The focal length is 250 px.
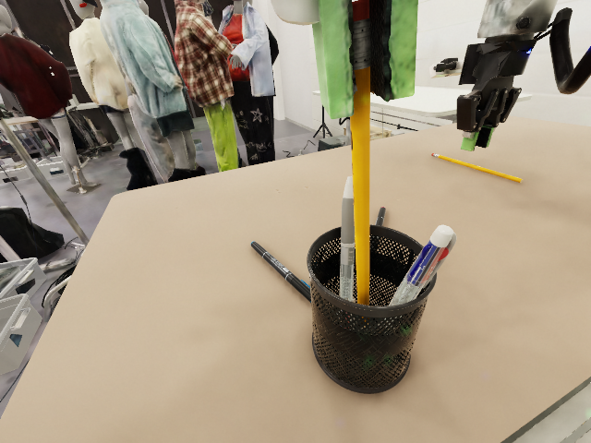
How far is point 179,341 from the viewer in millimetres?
234

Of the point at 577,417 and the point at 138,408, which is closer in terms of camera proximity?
the point at 138,408

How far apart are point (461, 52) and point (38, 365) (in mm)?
2603

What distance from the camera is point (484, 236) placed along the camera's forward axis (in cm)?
32.8

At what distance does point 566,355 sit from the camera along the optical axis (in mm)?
199

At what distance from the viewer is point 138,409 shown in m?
0.19

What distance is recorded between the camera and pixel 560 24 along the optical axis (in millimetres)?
353

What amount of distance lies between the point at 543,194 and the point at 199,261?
543mm

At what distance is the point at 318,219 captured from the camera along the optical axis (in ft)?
1.29

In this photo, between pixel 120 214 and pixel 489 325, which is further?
pixel 120 214

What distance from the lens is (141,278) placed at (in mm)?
311

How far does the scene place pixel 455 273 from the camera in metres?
0.28

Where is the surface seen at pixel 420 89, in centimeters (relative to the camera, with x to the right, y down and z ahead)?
(77.5, -81.5, 154.8)

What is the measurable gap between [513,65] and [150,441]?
24.98 inches

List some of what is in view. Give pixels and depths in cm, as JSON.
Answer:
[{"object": "light blue clothed mannequin", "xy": [145, 39], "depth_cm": 154.4}, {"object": "yellow pencil", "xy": [500, 173], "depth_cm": 46.7}]

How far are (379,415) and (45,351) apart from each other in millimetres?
302

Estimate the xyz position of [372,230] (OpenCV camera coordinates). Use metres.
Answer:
(0.062, 0.007, 0.201)

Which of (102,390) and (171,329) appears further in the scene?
(171,329)
